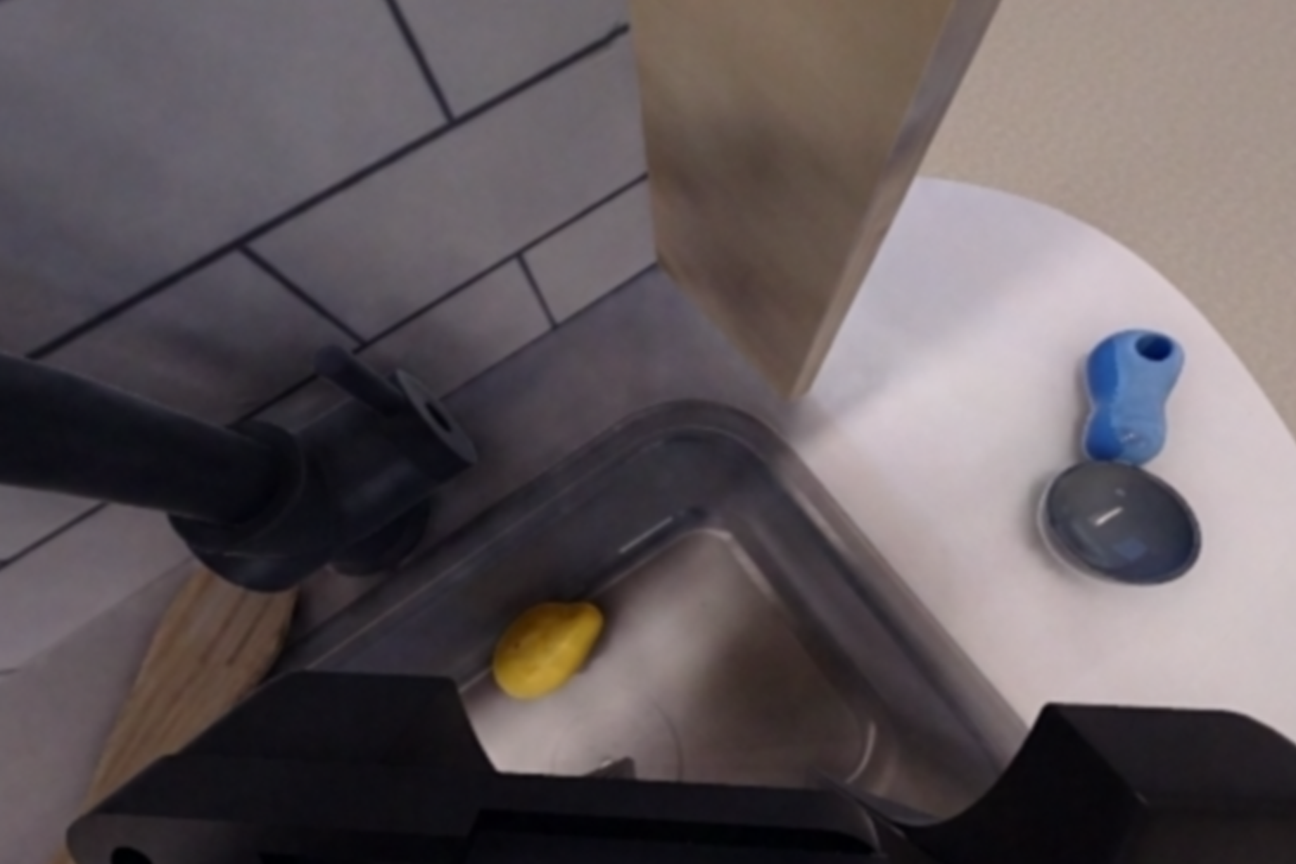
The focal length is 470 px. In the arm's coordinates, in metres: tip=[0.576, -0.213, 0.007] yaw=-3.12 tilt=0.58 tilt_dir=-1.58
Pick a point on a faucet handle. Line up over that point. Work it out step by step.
Faucet handle: at (423, 426)
Spot straight below the gripper: (714, 734)
Offset right in the picture ≈ -0.079 m
Offset up in the picture ≈ 0.091 m
Picture right, in the arm's axes = (cos(yaw), sin(yaw)) = (cos(-3.12), sin(-3.12)) = (-1.000, -0.022)
Picture up, in the arm's axes = (-sin(yaw), cos(yaw)) = (0.022, -1.000)
Move = offset right × picture right + offset up × picture up = -0.079 × (-1.000, -0.022) + 0.091 × (0.022, -1.000) = (0.081, -0.089) m
New position = tip + move = (0.576, -0.213) + (0.081, -0.089) = (0.657, -0.302) m
Length of the move = √(0.081² + (-0.089)²) = 0.120 m
Lined up already (within 0.02 m)? 0.120 ≥ 0.02, so no
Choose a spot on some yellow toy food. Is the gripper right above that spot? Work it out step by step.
Yellow toy food: at (547, 663)
Spot straight below the gripper: (714, 734)
Offset right in the picture ≈ -0.061 m
Offset up in the picture ≈ 0.027 m
Picture right, in the arm's axes = (cos(yaw), sin(yaw)) = (cos(-3.12), sin(-3.12)) = (-1.000, -0.022)
Picture up, in the arm's axes = (-sin(yaw), cos(yaw)) = (0.022, -1.000)
Move = offset right × picture right + offset up × picture up = -0.061 × (-1.000, -0.022) + 0.027 × (0.022, -1.000) = (0.062, -0.026) m
New position = tip + move = (0.576, -0.213) + (0.062, -0.026) = (0.638, -0.239) m
Length of the move = √(0.062² + (-0.026)²) = 0.067 m
Lined up (within 0.02 m)? 0.067 ≥ 0.02, so no
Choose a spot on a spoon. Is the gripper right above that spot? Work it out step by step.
Spoon: at (1076, 516)
Spot straight below the gripper: (714, 734)
Offset right in the picture ≈ 0.108 m
Offset up in the picture ≈ 0.080 m
Picture right, in the arm's axes = (cos(yaw), sin(yaw)) = (cos(-3.12), sin(-3.12)) = (-1.000, -0.022)
Picture up, in the arm's axes = (-sin(yaw), cos(yaw)) = (0.022, -1.000)
Move = offset right × picture right + offset up × picture up = 0.108 × (-1.000, -0.022) + 0.080 × (0.022, -1.000) = (-0.106, -0.082) m
New position = tip + move = (0.576, -0.213) + (-0.106, -0.082) = (0.470, -0.295) m
Length of the move = √((-0.106)² + (-0.082)²) = 0.134 m
Lined up (within 0.02 m)? 0.134 ≥ 0.02, so no
